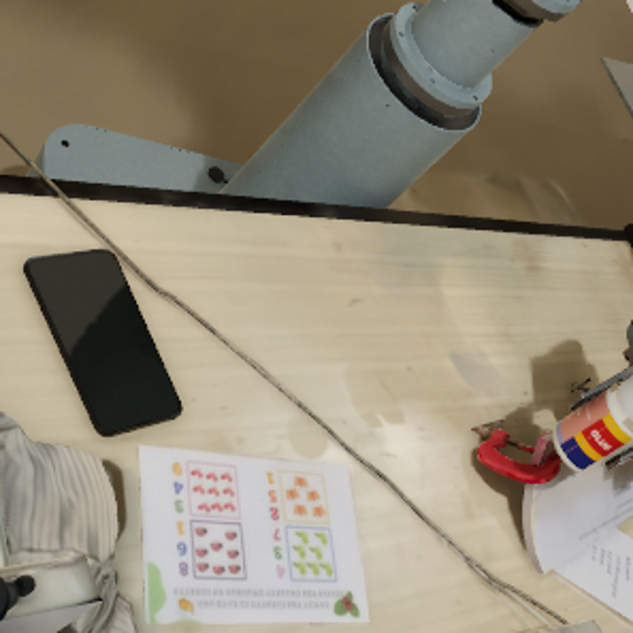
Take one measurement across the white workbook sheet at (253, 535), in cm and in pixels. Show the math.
Real size ≈ 14.9 cm
Endpoints: (253, 456), (253, 623)
Apparent size = 623 − 456 = 167 px
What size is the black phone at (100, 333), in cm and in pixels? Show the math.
Real size ≈ 17.0 cm
Endpoints: (65, 253), (143, 427)
Apparent size = √((143 − 65)² + (427 − 253)²) = 191 px
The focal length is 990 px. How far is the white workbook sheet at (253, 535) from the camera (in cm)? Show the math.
Depth = focal length × real size / apparent size = 990 × 14.9 / 167 = 88.3 cm
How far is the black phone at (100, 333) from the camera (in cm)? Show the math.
Depth = focal length × real size / apparent size = 990 × 17.0 / 191 = 88.1 cm
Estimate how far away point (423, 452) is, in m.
1.023
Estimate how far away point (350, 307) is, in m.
1.057
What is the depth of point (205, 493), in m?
0.848
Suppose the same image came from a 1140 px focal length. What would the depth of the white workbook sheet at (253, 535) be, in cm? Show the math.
Depth = focal length × real size / apparent size = 1140 × 14.9 / 167 = 101.7 cm
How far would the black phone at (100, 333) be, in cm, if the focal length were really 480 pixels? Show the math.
Depth = focal length × real size / apparent size = 480 × 17.0 / 191 = 42.7 cm
